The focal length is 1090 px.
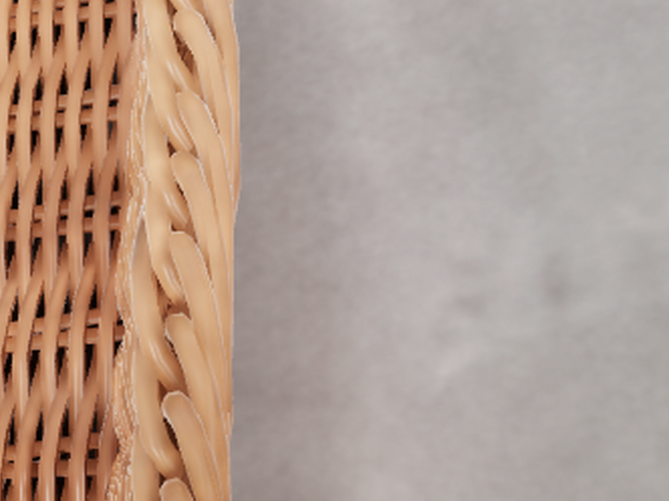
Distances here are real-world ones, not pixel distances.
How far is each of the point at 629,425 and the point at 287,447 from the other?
0.192ft

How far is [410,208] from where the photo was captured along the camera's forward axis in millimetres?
205

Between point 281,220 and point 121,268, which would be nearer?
point 121,268

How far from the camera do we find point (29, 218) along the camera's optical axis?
20.6 centimetres

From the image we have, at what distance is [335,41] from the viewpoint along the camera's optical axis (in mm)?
218

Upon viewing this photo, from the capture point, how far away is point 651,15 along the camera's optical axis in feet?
0.68

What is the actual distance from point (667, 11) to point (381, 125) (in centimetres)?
5.5

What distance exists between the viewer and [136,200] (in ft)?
0.57

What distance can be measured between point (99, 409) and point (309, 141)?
65mm

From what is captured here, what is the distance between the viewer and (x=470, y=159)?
20.6 centimetres

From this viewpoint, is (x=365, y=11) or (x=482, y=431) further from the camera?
(x=365, y=11)

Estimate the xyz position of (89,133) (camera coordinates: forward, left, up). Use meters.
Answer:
(0.216, 0.049, 0.024)

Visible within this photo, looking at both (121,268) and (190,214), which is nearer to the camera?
(190,214)

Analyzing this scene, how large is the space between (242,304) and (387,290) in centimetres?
2.7

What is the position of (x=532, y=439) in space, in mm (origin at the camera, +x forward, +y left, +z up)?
(189, -33, -32)

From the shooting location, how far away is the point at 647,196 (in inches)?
7.78

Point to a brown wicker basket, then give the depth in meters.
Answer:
(190, 186), 0.144 meters

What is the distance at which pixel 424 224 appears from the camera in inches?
8.02
